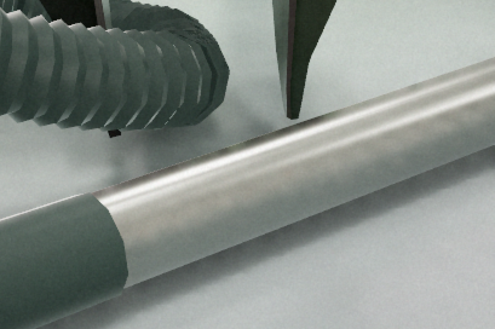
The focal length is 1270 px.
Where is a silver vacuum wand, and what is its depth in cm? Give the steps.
Location: (257, 179)
Edges: (292, 124), (322, 211)
Size in the image = √((322 - 292)² + (211 - 124)²) = 92 px
Physical size ≈ 3.0 cm
Distance from the camera = focal length · physical size / size in the image = 1270 · 3.0 / 92 = 41.4 cm
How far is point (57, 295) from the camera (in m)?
0.363
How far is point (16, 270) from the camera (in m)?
0.356
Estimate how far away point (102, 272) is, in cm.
37.1
